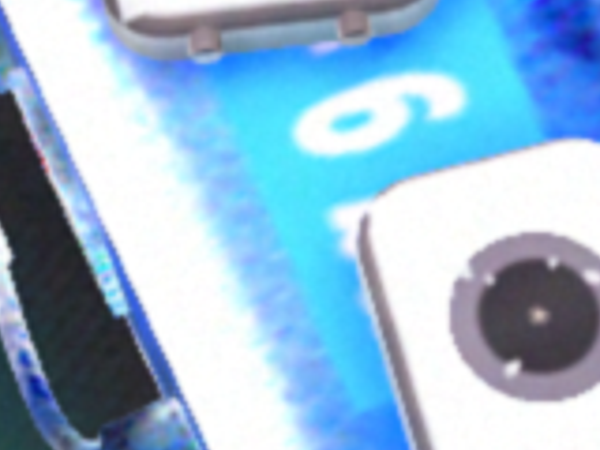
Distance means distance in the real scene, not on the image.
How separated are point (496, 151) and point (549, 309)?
0.03 m

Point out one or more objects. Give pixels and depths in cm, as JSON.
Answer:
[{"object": "white housing", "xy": [504, 433], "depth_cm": 24.7}]

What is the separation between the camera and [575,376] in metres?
0.25

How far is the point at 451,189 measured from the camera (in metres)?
0.26

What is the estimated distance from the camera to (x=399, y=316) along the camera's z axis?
0.25m

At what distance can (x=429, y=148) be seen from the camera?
0.907 feet

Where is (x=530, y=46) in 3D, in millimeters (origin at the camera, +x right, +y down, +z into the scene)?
(34, -27, 282)

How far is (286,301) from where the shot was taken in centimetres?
26.8

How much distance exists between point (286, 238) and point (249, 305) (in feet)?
0.04

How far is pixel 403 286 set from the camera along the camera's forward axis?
0.838ft

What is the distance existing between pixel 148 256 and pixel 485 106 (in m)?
0.05

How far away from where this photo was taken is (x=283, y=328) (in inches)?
10.50

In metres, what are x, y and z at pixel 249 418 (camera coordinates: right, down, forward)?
(-0.007, 0.027, 0.262)

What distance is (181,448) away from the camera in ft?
0.97
